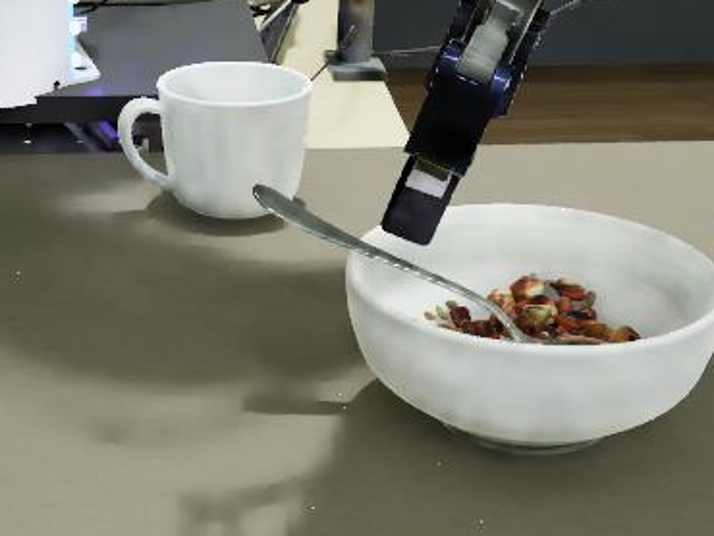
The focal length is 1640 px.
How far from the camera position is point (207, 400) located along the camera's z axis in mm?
743

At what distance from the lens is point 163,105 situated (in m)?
0.94

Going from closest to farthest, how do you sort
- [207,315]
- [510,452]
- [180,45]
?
[510,452]
[207,315]
[180,45]

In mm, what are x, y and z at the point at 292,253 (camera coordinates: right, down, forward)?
(-36, -8, 911)

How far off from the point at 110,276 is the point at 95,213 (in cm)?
9.8

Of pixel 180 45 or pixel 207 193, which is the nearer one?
pixel 207 193

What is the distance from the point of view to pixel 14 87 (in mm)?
1196

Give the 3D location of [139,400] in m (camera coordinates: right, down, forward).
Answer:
(-0.098, 0.060, 0.741)

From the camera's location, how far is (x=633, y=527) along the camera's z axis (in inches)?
25.86

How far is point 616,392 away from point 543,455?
6.6cm

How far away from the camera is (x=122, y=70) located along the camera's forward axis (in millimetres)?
1279

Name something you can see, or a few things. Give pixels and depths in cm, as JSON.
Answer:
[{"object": "silver spoon", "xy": [357, 245], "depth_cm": 72.7}, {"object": "white mug", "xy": [217, 112], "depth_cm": 91.6}]

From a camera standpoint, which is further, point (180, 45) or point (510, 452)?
point (180, 45)

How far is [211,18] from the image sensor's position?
4.740 feet

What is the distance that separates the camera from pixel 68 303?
0.84 m

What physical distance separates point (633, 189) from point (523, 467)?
0.37 meters

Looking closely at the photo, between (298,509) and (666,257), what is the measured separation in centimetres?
21.5

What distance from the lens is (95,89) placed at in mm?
1228
